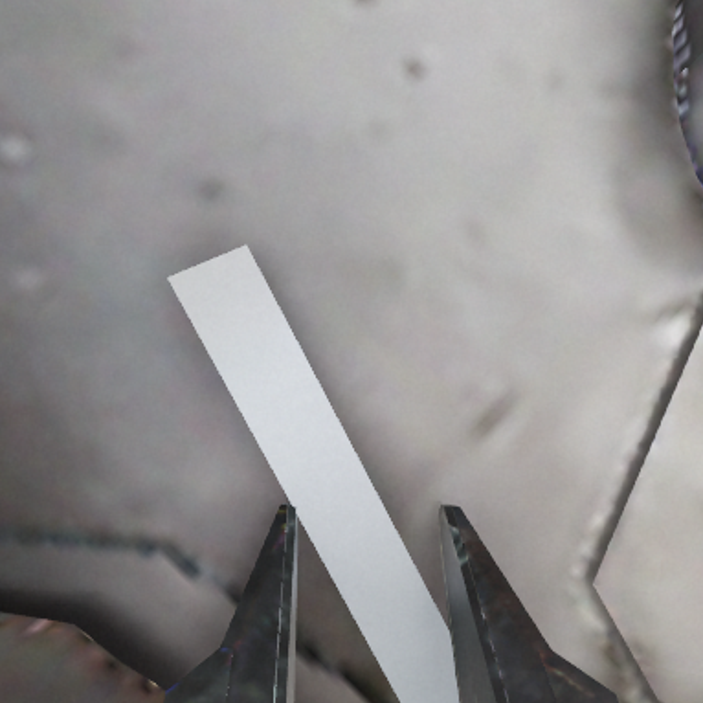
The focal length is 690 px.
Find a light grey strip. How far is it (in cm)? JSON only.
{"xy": [307, 439], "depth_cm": 10.0}
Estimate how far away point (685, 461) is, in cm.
9.9
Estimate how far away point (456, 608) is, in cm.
9.1
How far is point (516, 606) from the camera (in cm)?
8.2
